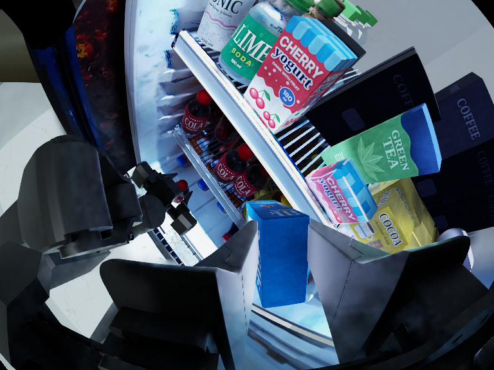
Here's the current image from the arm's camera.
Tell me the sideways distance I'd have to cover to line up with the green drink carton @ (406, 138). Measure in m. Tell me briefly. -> Roughly 0.109 metres to the right.
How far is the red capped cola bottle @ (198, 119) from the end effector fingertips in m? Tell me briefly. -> 0.320 metres away.
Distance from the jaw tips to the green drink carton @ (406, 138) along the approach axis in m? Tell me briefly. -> Looks like 0.041 metres.
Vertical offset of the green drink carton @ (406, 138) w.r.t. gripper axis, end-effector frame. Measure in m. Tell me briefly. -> Approximately 0.052 metres up.
